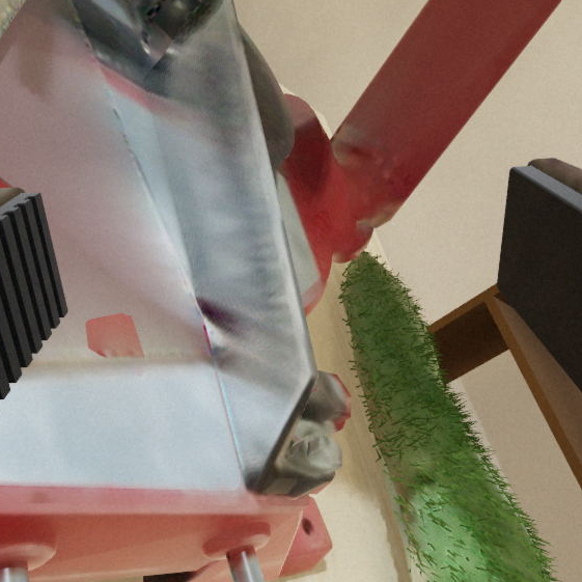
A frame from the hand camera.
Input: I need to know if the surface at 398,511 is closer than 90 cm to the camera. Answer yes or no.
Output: yes
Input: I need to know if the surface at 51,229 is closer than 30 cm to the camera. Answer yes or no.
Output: yes
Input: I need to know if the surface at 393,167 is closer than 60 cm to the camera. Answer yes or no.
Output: yes
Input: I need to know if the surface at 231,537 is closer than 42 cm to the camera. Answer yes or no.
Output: yes
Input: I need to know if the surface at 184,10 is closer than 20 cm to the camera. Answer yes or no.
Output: no
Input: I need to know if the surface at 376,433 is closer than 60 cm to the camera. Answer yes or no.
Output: yes
